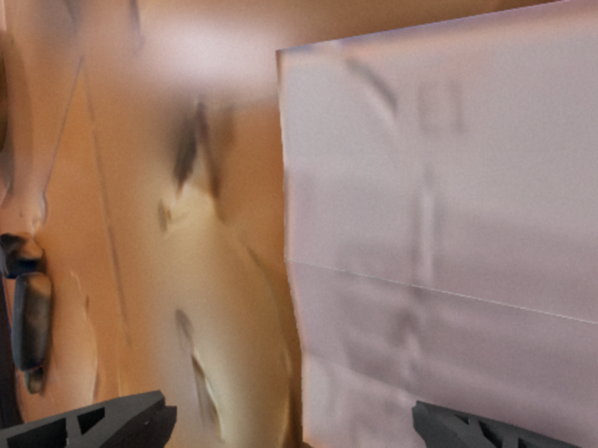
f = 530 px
What's the range from the camera to point [336, 149]? (in cm) approximately 12 cm
Tell me whether point [6, 310] is closer to the camera than point [346, 415]. no
Give me the range from the camera to point [310, 112]. (in cm) approximately 13 cm
what depth is point [330, 230] at
(in cm) approximately 13 cm
So how far away from us is point [578, 208] in this picture? (in cm) approximately 9 cm
How far does point [358, 446] lie from the point of view of this shot? (in cm) approximately 13 cm
Please determine how far apart point [358, 446] and point [6, 310] are. (in cm) approximately 39 cm
